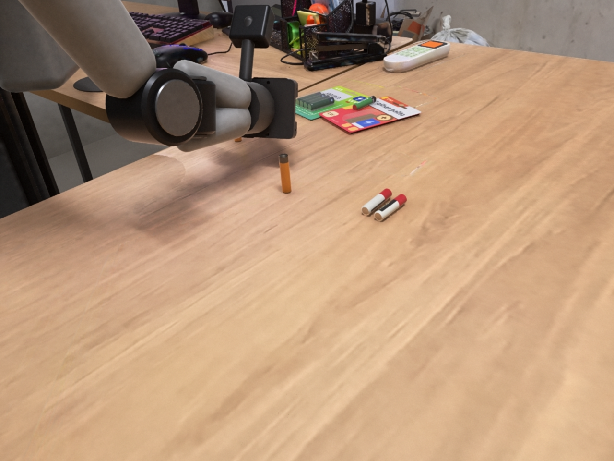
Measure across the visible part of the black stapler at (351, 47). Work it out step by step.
Real size ≈ 14.1 cm
Edges: (308, 51), (384, 45)
Size in pixels = √((384 − 308)² + (51 − 45)²) = 76 px
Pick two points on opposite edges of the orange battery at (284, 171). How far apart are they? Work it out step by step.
Real size ≈ 4.5 cm
Edges: (283, 153), (286, 193)
Size in pixels = √((286 − 283)² + (193 − 153)²) = 40 px
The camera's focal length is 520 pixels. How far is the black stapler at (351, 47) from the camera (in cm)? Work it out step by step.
Depth = focal length × real size ÷ size in pixels = 520 × 14.1 ÷ 76 = 96.5 cm
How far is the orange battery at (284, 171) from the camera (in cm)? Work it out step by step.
Depth = focal length × real size ÷ size in pixels = 520 × 4.5 ÷ 40 = 58.5 cm
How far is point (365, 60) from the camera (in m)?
0.96
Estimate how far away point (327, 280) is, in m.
0.44
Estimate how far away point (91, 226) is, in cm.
54.1
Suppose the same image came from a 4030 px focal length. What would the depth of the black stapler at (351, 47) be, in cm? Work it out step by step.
Depth = focal length × real size ÷ size in pixels = 4030 × 14.1 ÷ 76 = 747.7 cm
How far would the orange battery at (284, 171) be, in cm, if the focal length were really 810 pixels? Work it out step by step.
Depth = focal length × real size ÷ size in pixels = 810 × 4.5 ÷ 40 = 91.1 cm
